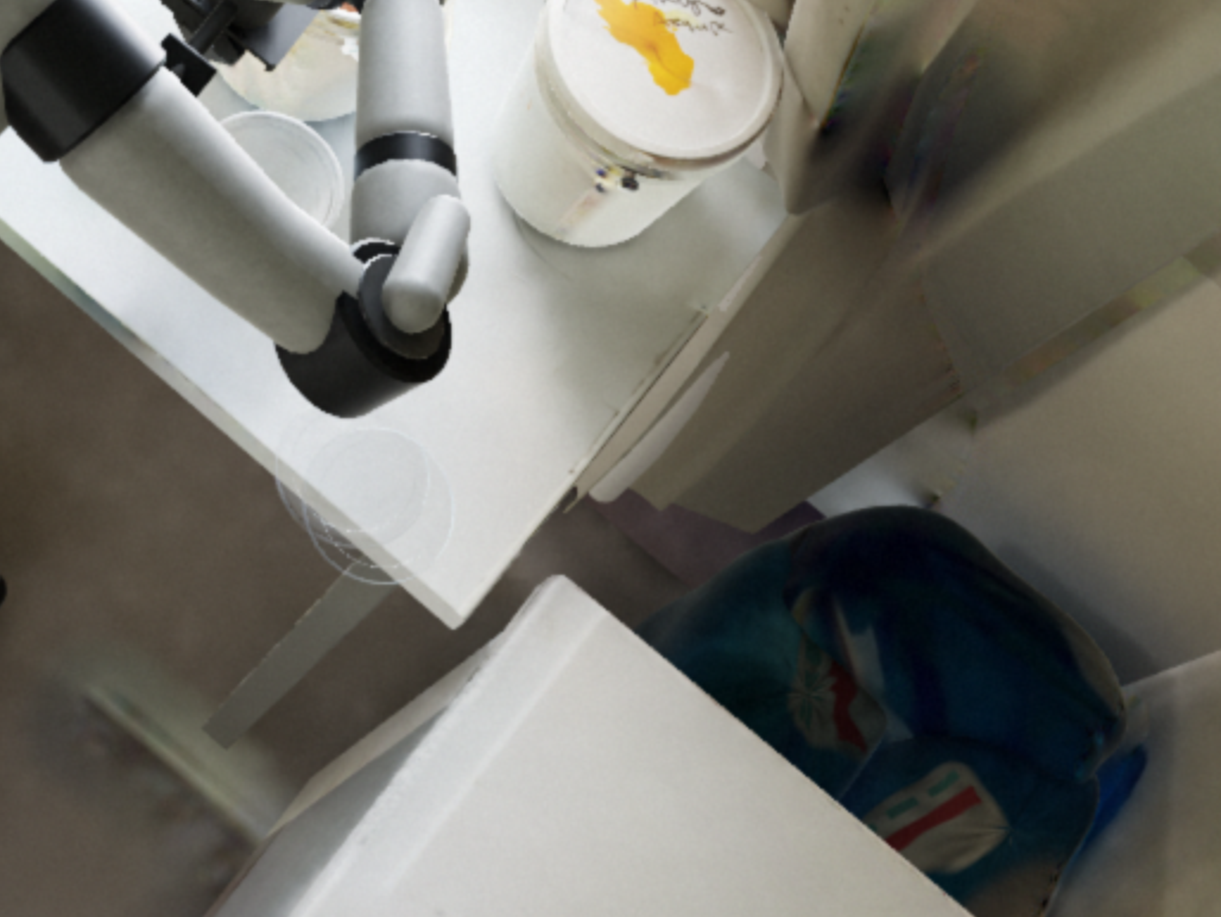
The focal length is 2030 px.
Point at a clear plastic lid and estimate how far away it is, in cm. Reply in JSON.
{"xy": [395, 488], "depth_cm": 158.8}
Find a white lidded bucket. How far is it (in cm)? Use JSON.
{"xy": [576, 205], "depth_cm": 165.6}
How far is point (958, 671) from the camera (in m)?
1.948
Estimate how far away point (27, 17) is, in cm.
102.8
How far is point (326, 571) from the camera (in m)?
2.464
